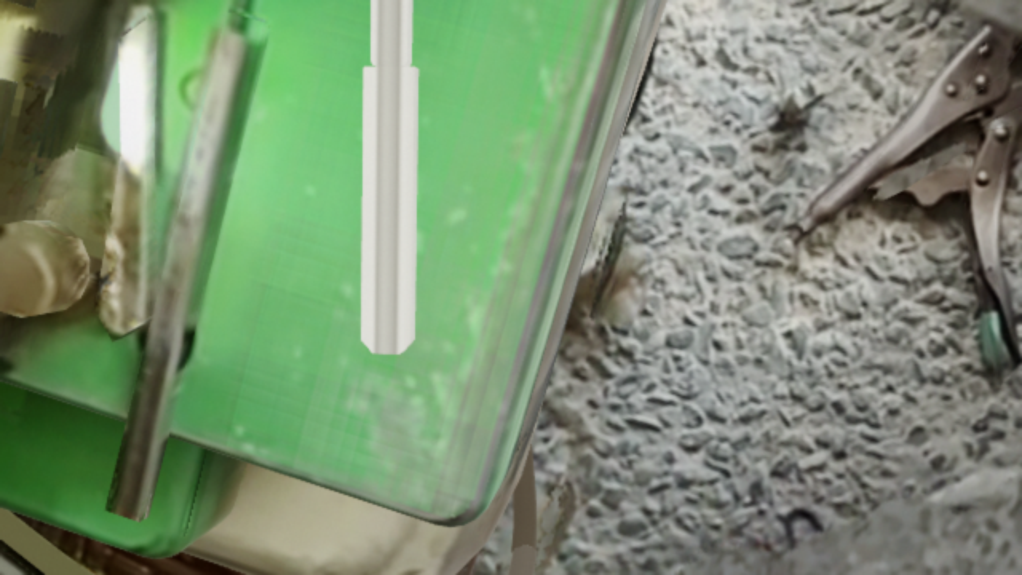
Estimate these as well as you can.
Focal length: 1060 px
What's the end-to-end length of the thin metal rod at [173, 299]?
It comes to about 7.9 centimetres.
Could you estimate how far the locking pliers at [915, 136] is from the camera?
56.9 centimetres or so.
